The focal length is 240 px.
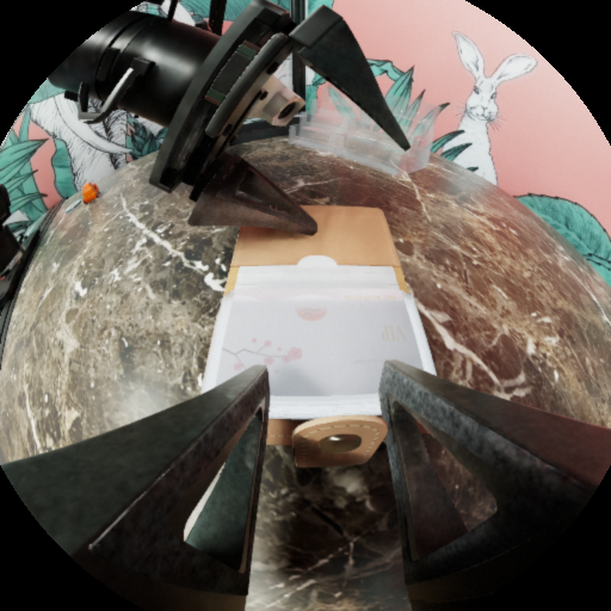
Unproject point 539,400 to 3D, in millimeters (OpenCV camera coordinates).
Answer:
(137, 55, 82)

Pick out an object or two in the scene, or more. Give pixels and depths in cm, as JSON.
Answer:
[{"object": "white card", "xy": [313, 294], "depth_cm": 11.5}]

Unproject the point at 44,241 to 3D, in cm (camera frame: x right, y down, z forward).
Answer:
(-42.0, -10.3, 20.3)

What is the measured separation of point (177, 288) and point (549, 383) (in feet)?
0.805

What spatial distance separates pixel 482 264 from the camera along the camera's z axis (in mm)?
148

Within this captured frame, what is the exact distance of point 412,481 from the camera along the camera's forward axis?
0.153 feet

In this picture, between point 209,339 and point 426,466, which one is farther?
point 209,339

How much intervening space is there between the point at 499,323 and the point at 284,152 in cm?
32.9

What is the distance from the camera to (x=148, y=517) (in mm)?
12

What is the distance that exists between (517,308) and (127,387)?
248mm

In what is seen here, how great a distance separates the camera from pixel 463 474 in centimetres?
6.8

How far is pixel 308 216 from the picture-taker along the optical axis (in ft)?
0.497

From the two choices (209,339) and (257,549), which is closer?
(257,549)

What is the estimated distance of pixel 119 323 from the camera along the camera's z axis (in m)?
0.116

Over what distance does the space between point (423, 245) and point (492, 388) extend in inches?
4.36

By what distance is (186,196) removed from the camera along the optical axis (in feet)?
0.699

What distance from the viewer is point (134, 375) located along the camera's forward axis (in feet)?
0.319

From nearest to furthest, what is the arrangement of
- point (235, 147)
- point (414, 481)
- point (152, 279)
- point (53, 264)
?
point (414, 481) < point (152, 279) < point (53, 264) < point (235, 147)
